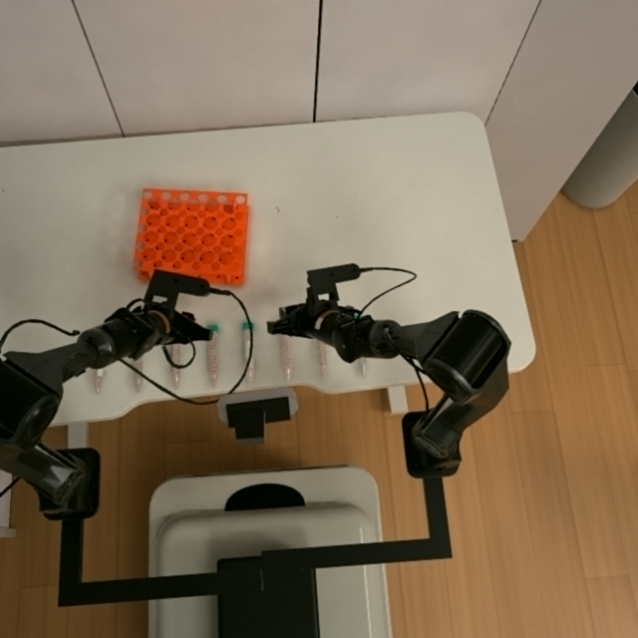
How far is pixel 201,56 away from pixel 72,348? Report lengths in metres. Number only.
0.67
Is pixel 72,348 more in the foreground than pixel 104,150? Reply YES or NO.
YES.
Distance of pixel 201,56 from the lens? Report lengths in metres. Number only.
1.31
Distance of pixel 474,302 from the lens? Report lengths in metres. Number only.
1.39
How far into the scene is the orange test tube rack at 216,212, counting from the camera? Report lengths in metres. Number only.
1.37
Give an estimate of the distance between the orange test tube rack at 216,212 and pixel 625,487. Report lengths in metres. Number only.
1.43
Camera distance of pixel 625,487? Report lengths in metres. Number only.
2.02
